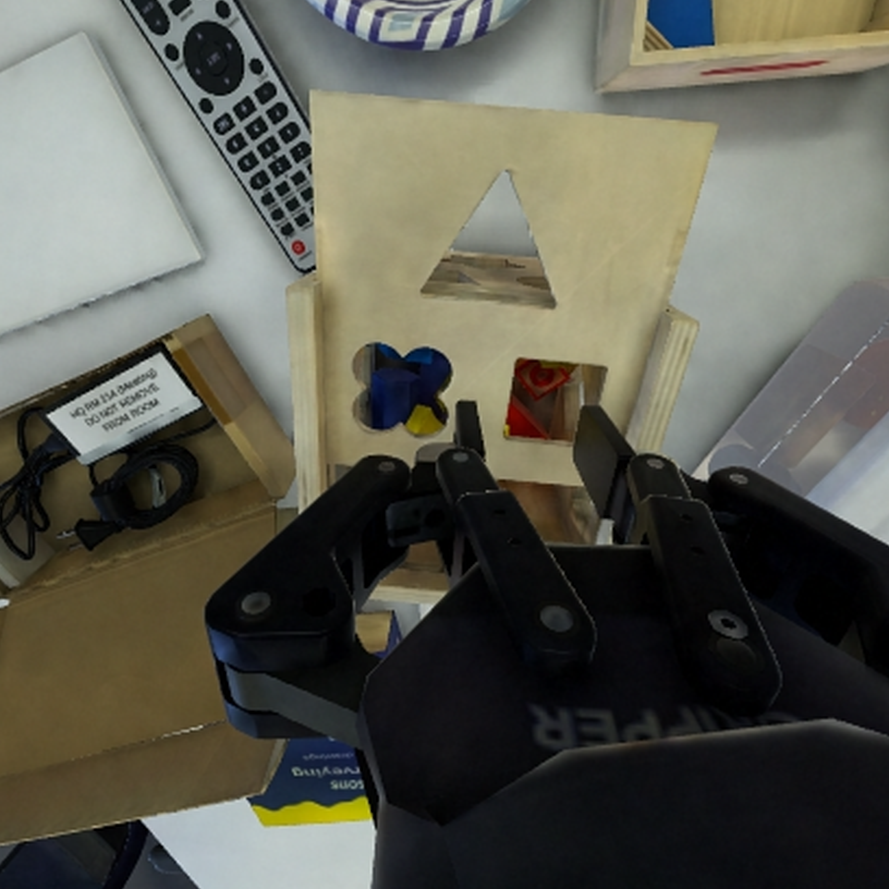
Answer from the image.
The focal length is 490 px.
**Is the black power adapter cable at pixel [105, 493] less than 25 inches away from the gripper tips or not?**
Yes

**Is the plastic bin at pixel [868, 362] less than 20 inches away from the gripper tips or not?**
Yes

**Is the surface at [768, 199] less than 3 inches away from the gripper tips or not?**
No

**Is the surface at [81, 698] less than 7 inches away from the gripper tips or not?**
No

